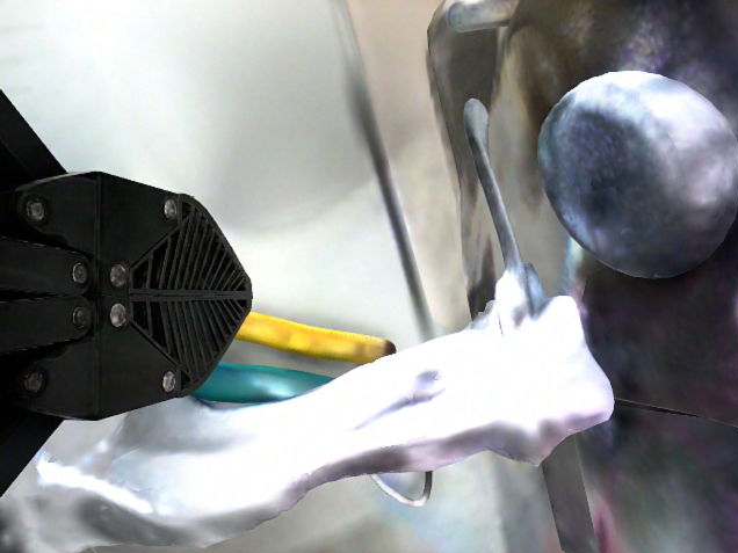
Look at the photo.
Figure out the distance from the fingertips to pixel column 561, row 383. Tell me briefly.
Looks like 105mm.

Relative to my fingertips, how far to the side is pixel column 262, row 421? Tell me briefly.
Something like 4mm to the right.

Pixel column 262, row 421: does the gripper go up or down in its camera picture to point straight at it? Tell me briefly.
That's a move down.

how far up or down should you move the gripper, in its own frame, to line up on pixel column 585, row 516? Tell me briefly.
85mm down relative to the gripper axis.

